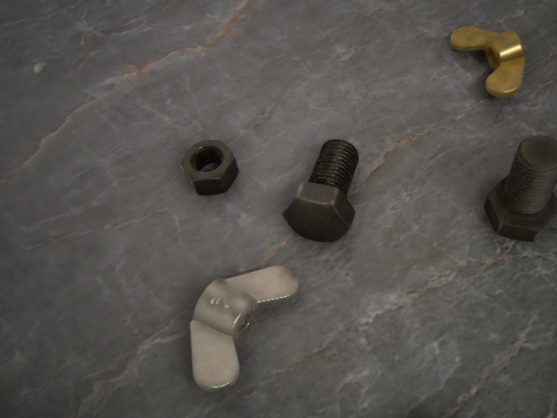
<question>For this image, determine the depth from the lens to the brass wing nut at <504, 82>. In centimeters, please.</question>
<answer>About 26.6 cm from the camera.</answer>
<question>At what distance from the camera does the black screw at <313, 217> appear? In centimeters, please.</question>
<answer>I'd say 23.5 cm.</answer>
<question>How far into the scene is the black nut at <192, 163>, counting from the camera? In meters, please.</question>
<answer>0.263 m or so.</answer>
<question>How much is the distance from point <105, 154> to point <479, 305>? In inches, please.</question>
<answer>It comes to 6.8 in.</answer>
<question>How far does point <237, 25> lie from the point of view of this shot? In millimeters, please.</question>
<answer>It's 323 mm away.</answer>
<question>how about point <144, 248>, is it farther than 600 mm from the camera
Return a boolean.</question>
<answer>False</answer>
